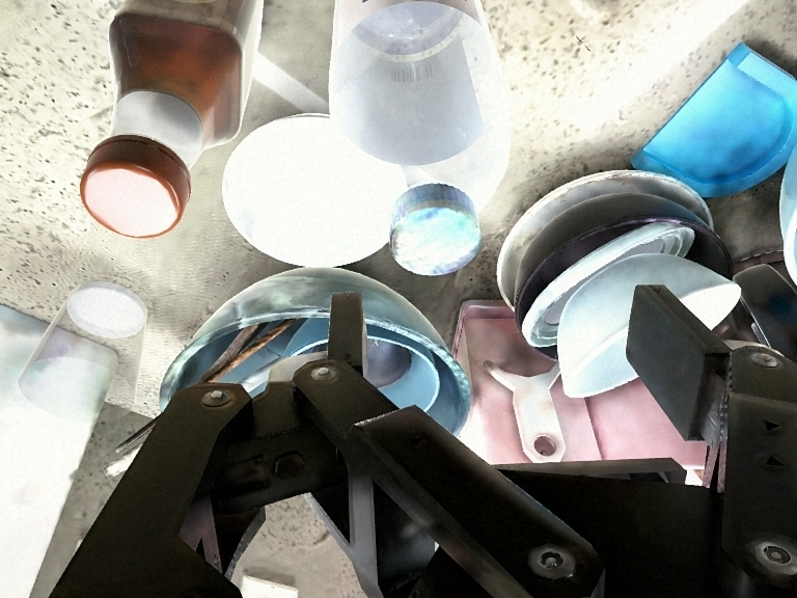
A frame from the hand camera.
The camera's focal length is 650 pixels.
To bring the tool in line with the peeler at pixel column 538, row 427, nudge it right.
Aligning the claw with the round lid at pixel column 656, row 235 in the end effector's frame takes 17cm to the right and 7cm down.
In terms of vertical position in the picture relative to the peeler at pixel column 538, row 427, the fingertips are further up.
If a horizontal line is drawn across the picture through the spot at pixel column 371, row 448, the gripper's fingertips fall above it.
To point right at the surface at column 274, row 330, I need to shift 11cm to the left and 18cm down.
